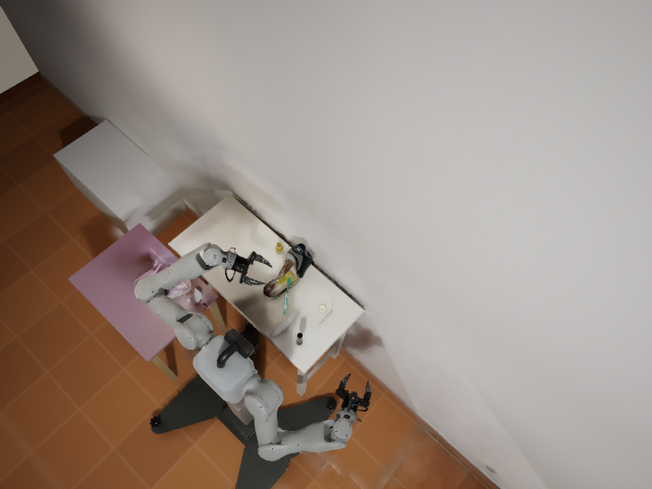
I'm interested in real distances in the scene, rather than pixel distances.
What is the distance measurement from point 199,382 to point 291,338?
102.1 centimetres

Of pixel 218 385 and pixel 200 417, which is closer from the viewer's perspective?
pixel 218 385

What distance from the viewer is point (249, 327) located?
315.5 centimetres

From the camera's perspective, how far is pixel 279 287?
7.947 ft

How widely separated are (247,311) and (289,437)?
640mm

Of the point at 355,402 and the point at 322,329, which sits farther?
the point at 322,329

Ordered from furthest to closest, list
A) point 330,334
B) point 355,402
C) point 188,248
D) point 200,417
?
point 200,417
point 188,248
point 330,334
point 355,402

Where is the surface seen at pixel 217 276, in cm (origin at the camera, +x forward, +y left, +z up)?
(245.5, 54.2, -16.0)

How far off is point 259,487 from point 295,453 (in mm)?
269

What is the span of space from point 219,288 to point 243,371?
2.153 ft

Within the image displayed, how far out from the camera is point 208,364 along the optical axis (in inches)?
73.30

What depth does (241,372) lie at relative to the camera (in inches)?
73.24

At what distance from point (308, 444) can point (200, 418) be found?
48.06 inches

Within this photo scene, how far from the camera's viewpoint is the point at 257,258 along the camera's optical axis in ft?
6.942

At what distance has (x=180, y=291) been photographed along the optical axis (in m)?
2.624

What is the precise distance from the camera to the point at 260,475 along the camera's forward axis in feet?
9.256

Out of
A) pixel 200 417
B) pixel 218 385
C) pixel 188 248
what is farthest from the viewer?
pixel 200 417

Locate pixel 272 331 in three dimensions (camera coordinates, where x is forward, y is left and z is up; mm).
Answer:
(2345, 255, -415)

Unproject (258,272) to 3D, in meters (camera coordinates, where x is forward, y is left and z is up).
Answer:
(2.478, 0.341, -0.141)

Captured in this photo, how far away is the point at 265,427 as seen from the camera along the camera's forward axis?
75.96 inches

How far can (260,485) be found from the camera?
9.177ft

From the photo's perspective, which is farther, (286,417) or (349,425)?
(286,417)

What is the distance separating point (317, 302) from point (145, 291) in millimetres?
809
